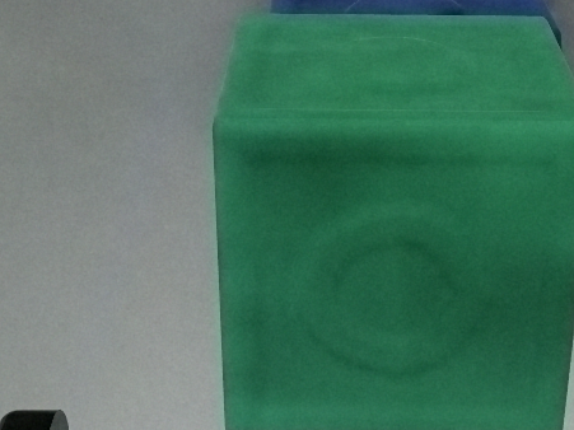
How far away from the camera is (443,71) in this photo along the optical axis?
199 mm

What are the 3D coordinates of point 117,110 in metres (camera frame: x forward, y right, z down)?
(0.294, -0.038, -0.023)

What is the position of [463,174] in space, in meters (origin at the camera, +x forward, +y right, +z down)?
(0.183, 0.025, -0.006)

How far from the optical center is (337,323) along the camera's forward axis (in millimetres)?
193

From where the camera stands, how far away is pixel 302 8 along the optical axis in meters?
0.267

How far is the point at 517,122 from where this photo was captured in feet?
0.590

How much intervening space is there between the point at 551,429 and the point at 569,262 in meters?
0.030

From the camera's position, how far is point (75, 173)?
30.1cm

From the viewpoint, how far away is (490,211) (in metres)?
0.185

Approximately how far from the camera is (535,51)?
0.208 meters

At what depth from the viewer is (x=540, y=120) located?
180 mm

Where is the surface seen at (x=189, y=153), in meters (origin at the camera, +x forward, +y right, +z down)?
(0.298, -0.022, -0.014)

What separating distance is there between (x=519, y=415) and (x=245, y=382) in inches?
1.71

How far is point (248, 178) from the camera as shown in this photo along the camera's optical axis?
184 millimetres
